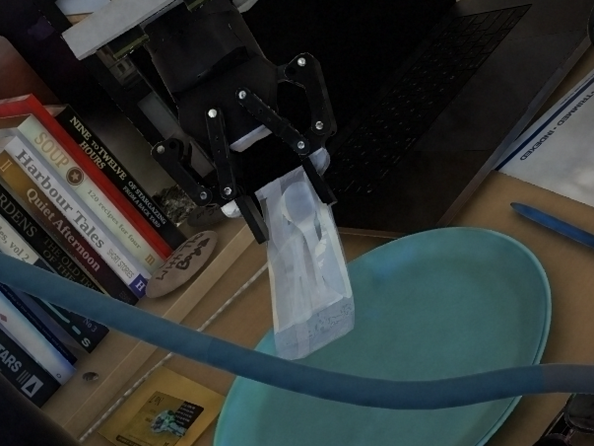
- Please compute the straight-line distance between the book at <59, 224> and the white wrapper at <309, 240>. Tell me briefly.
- approx 34.5 cm
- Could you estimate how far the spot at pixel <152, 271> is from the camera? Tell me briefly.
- 96.8 cm or so.
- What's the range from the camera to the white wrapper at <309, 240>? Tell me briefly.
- I'd say 65.3 cm.
